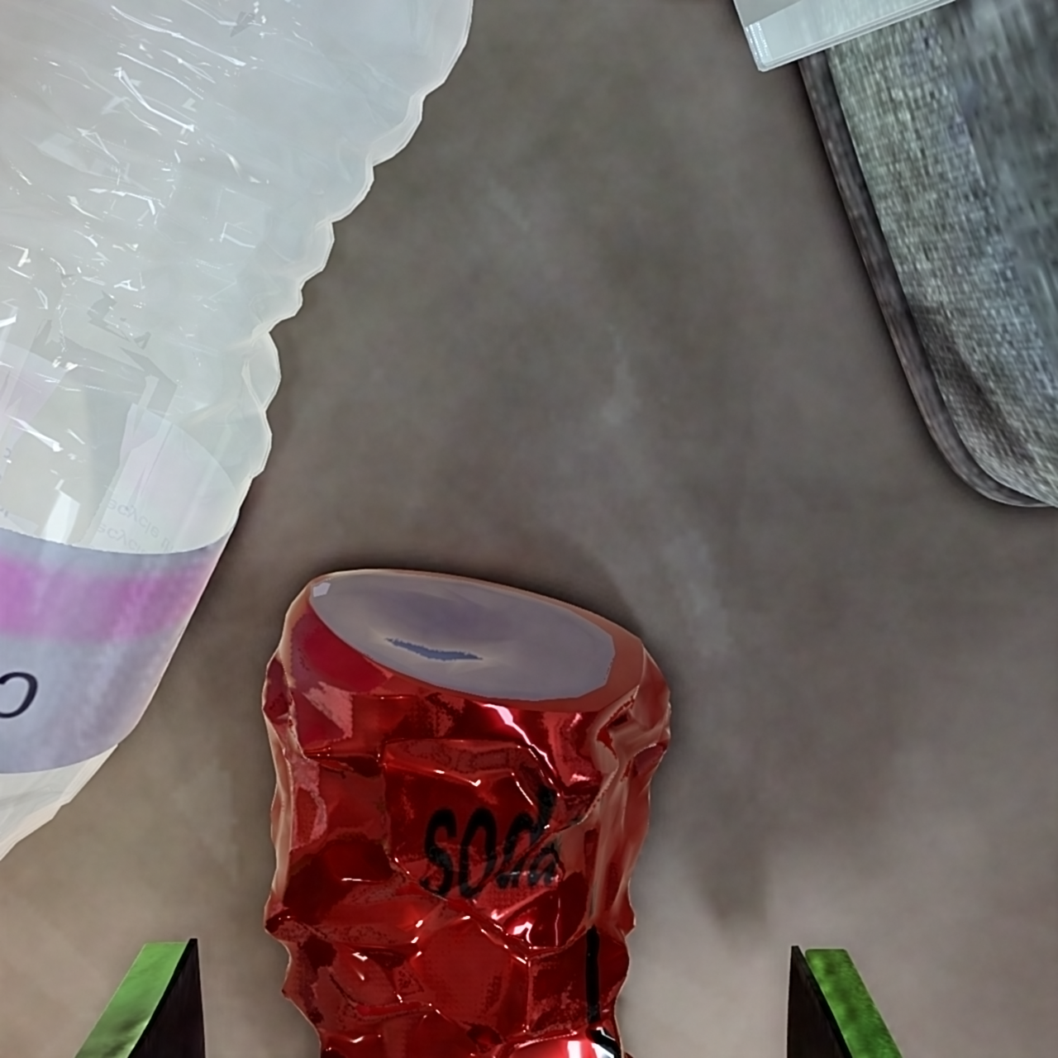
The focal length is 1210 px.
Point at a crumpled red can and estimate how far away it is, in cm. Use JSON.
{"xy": [499, 717], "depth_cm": 13.9}
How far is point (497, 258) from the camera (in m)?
0.172
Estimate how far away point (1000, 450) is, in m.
0.164
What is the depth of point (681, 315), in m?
0.174
